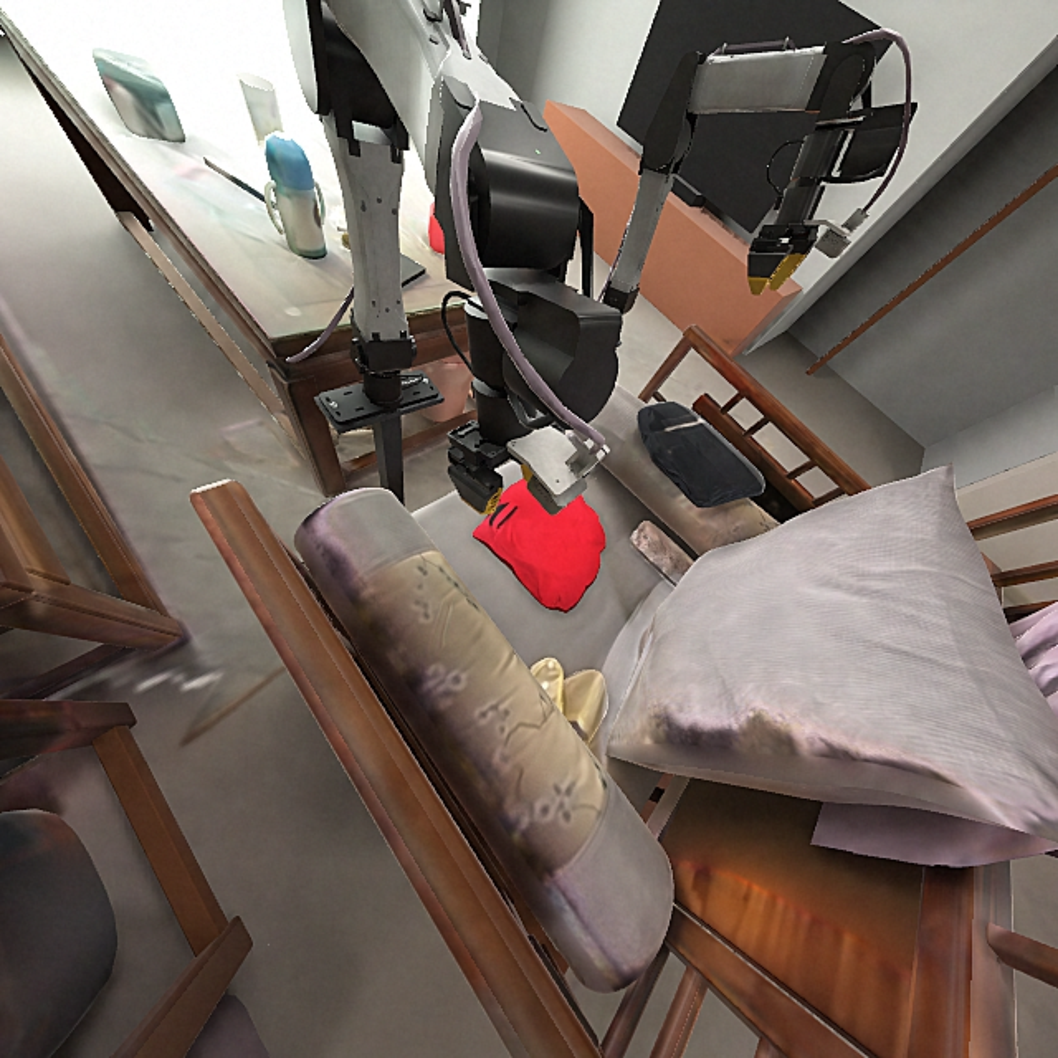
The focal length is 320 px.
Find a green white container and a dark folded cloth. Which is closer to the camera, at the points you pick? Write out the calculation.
Green white container: at (142, 106), depth ≈ 64.6 cm
Dark folded cloth: at (703, 480), depth ≈ 58.5 cm
Depths: 58.5 < 64.6
Closer to the camera: dark folded cloth
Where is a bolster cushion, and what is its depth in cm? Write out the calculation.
Pixel: (526, 748)
Edges: (333, 497), (652, 960)
Apparent span = √((652 − 333)² + (960 − 497)²) = 562 px
True span ≈ 57.3 cm
Distance from the camera = focal length × true span ÷ apparent span = 320 × 57.3 ÷ 562 = 32.6 cm
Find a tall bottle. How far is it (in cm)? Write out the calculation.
Pixel: (298, 215)
Edges: (271, 219), (325, 217)
Apparent span = √((325 − 271)² + (219 − 217)²) = 54 px
True span ≈ 10.9 cm
Distance from the camera = focal length × true span ÷ apparent span = 320 × 10.9 ÷ 54 = 64.6 cm
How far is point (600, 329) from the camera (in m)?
0.18
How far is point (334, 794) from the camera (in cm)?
70.1
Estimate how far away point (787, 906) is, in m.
0.29
